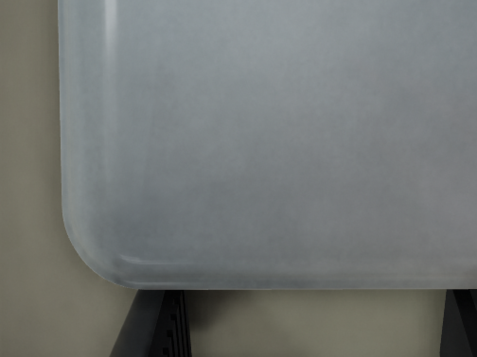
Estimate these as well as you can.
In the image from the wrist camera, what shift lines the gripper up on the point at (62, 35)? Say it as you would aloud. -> left by four centimetres; up by five centimetres
